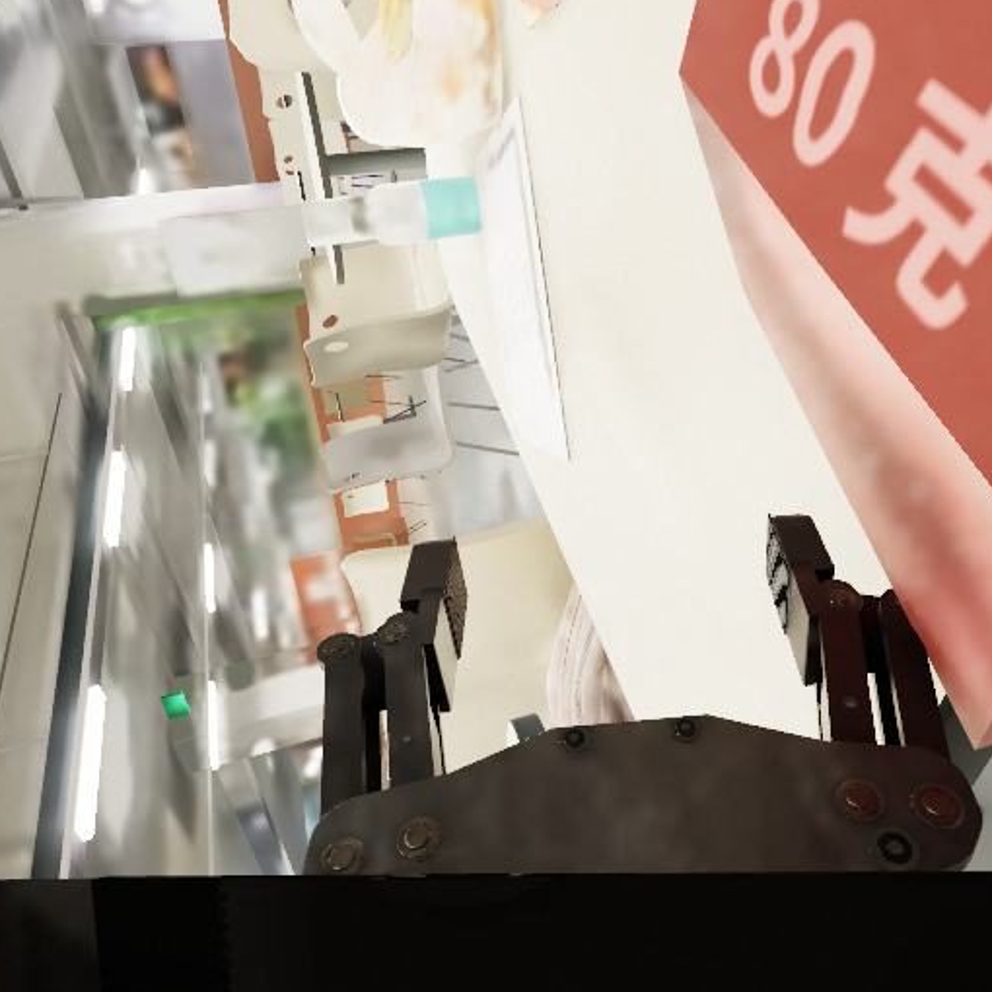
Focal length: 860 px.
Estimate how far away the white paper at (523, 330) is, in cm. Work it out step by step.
Actual span ≈ 17.6 cm
Endpoints: (496, 124), (540, 449)
Apparent span = √((540 - 496)² + (449 - 124)²) = 328 px
Depth = focal length × actual span / apparent span = 860 × 17.6 / 328 = 46.1 cm
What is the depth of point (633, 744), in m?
0.13
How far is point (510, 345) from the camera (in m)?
0.51
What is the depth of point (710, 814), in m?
0.12
